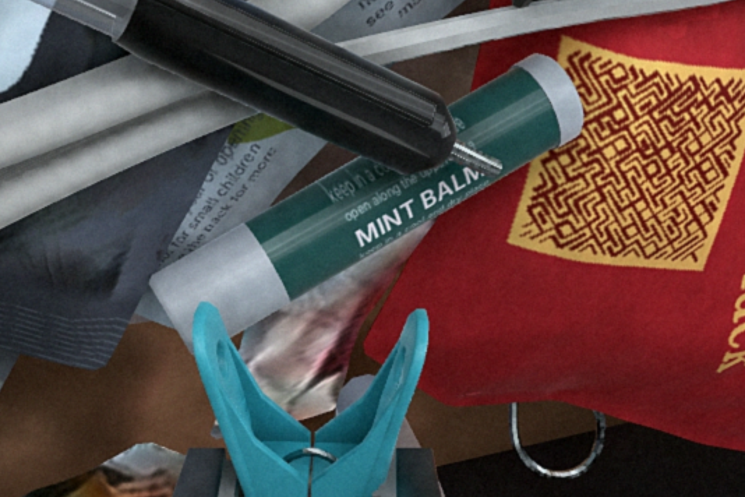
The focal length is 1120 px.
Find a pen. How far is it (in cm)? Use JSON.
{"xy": [166, 17], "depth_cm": 13.6}
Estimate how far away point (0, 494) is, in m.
0.24
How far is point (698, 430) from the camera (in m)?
0.24
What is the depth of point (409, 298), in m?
0.21
